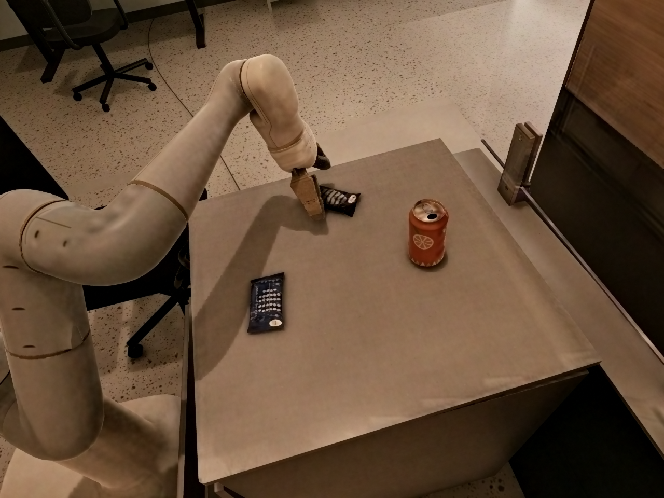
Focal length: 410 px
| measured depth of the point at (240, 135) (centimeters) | 261.5 |
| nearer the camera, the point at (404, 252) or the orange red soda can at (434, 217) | orange red soda can at (434, 217) |
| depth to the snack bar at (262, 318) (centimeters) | 73.4 |
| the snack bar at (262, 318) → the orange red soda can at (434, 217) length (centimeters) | 34.8 |
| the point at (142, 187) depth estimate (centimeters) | 52.2 |
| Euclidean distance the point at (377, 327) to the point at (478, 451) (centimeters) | 43.3 |
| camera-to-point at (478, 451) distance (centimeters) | 90.2 |
